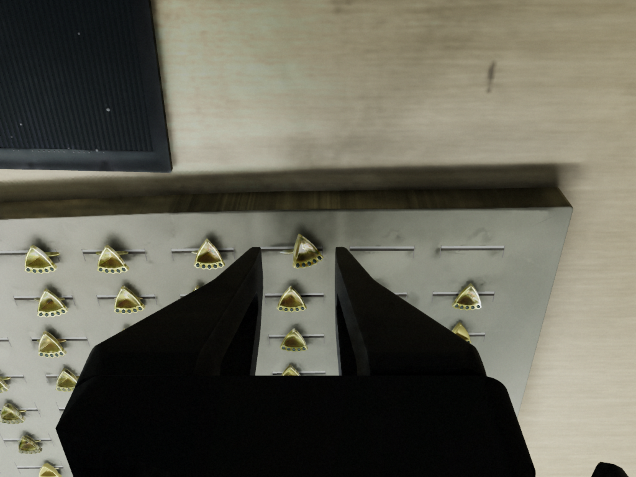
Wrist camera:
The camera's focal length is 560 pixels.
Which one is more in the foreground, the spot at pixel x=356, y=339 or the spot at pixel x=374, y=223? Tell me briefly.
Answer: The spot at pixel x=356, y=339 is nearer the lens.
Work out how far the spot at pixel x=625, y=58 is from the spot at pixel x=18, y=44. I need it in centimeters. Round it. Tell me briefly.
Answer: About 17 centimetres, straight-line.
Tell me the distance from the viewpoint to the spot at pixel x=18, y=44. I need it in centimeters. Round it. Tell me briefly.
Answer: 15 centimetres, roughly.
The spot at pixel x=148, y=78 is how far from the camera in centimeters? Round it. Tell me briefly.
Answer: Roughly 16 centimetres.
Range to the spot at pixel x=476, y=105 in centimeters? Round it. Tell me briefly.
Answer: 16 centimetres or so.
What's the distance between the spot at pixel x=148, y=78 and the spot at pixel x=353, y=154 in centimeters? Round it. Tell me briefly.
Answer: That's roughly 6 centimetres.
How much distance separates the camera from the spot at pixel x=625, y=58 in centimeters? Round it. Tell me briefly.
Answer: 16 centimetres.
